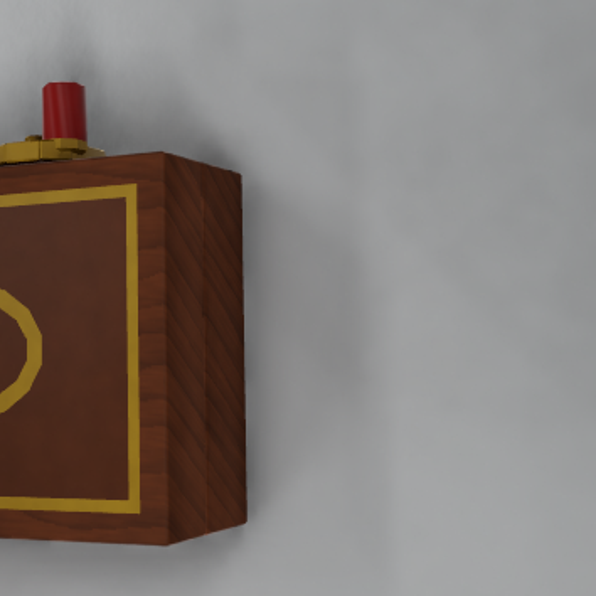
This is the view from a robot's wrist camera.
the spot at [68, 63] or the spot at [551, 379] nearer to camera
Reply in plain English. That would be the spot at [551, 379].
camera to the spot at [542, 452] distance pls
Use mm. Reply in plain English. I'd say 200 mm.
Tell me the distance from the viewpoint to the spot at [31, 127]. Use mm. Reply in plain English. I'd estimate 243 mm.
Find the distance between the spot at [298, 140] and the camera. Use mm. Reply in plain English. About 219 mm from the camera.
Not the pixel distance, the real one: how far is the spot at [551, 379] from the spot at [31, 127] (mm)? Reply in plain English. Best guess: 112 mm.
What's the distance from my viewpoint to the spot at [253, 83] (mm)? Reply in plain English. 223 mm, roughly.
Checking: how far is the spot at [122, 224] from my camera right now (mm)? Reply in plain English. About 200 mm.
